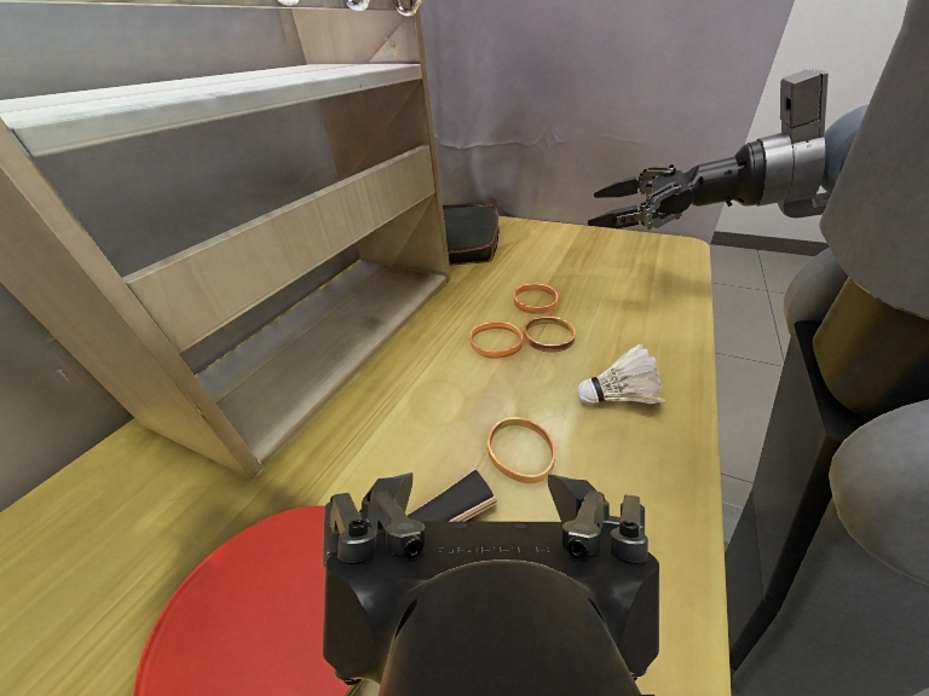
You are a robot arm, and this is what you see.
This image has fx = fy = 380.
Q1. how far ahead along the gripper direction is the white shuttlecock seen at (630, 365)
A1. 15.8 centimetres.

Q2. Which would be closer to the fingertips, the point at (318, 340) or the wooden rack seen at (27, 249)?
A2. The wooden rack seen at (27, 249).

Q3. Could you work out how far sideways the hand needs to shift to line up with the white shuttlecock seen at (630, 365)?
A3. 15.8 centimetres to the right.

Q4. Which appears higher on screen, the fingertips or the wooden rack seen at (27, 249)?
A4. The wooden rack seen at (27, 249).

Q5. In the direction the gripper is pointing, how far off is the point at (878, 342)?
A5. 1.4 centimetres.

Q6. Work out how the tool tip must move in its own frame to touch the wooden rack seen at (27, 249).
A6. 28.1 centimetres to the left, 13.7 centimetres up, 2.3 centimetres forward.

